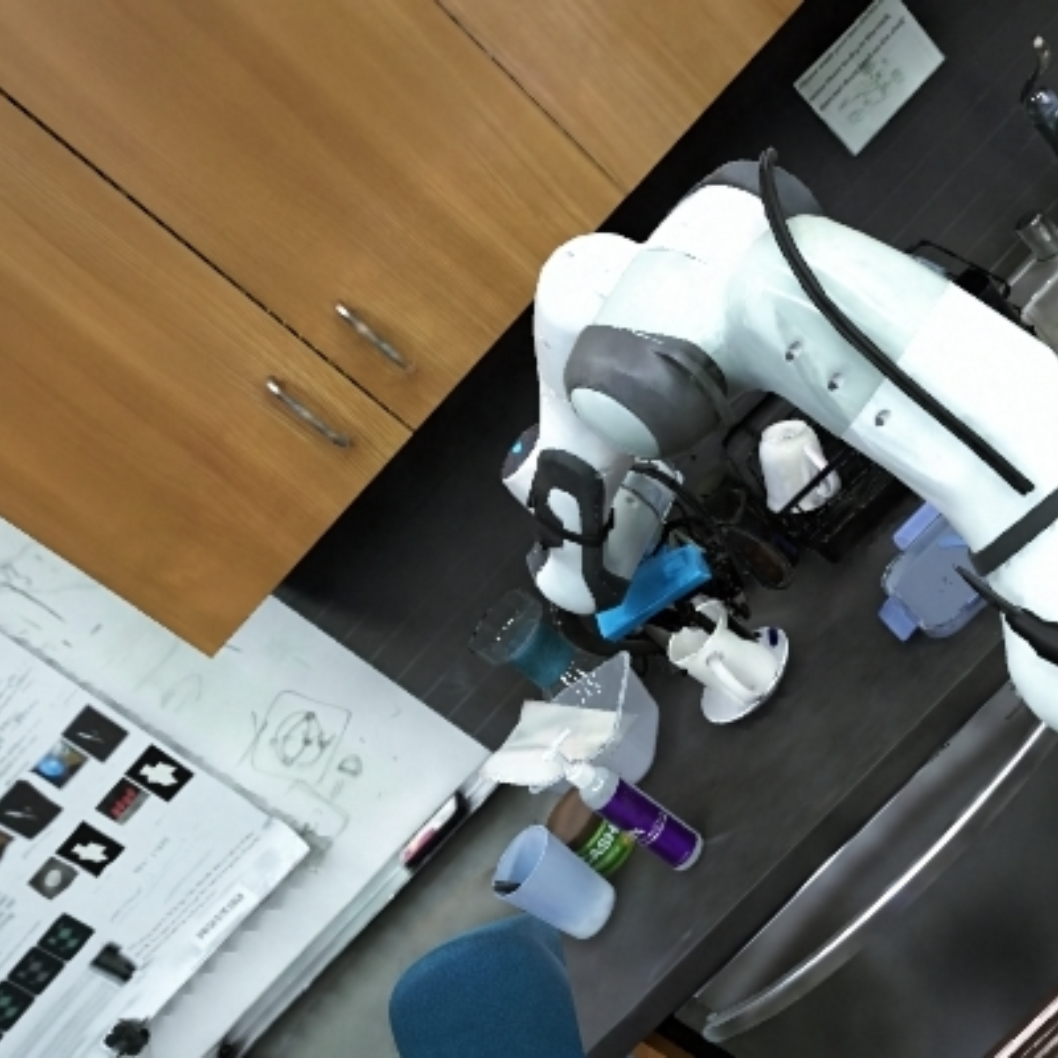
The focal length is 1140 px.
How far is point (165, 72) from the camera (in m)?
1.091
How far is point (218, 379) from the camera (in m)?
1.187
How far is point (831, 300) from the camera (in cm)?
62.6
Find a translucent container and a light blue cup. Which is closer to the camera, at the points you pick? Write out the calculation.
Translucent container: pixel (614, 681), depth ≈ 154.0 cm
Light blue cup: pixel (535, 858), depth ≈ 134.0 cm
Depths: 134.0 < 154.0
Closer: light blue cup
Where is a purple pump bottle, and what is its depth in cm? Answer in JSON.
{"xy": [649, 829], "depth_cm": 122.7}
